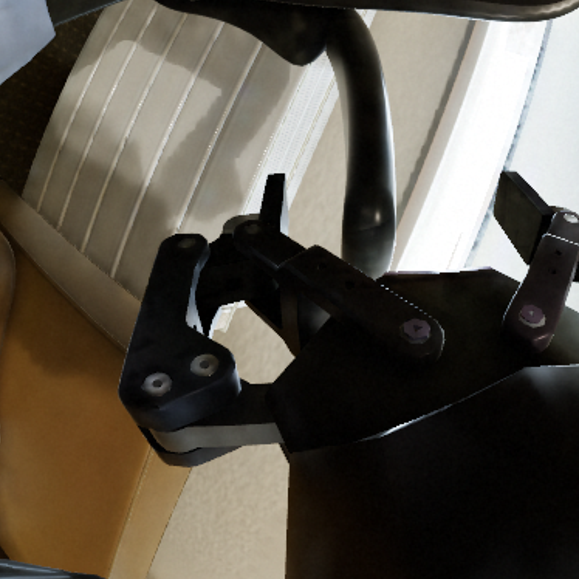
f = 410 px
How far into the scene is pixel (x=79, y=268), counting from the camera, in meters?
0.456 m from the camera.
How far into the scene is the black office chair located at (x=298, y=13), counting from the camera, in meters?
0.253 m from the camera.
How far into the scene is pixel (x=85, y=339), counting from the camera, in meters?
0.361 m from the camera.
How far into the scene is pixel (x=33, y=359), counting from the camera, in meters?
0.394 m from the camera.
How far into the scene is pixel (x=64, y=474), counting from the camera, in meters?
0.383 m from the camera.
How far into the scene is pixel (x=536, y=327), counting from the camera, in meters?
0.073 m from the camera.
